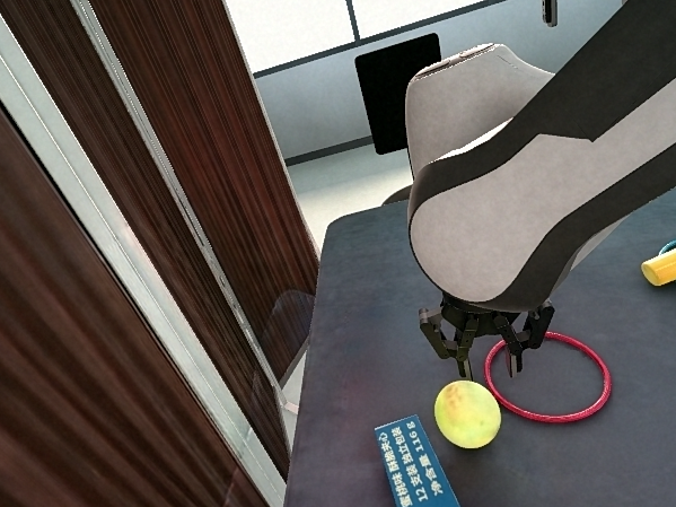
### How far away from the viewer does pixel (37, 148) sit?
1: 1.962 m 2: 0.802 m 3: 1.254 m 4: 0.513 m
4

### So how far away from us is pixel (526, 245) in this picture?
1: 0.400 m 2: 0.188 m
2

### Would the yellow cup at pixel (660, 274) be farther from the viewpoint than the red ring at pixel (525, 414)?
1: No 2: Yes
2

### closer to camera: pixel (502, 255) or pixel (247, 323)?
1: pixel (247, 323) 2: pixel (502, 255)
2

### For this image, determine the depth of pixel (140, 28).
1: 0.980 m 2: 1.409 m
1

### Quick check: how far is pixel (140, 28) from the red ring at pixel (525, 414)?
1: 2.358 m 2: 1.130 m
2

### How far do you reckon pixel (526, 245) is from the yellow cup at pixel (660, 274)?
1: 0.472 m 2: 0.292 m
1

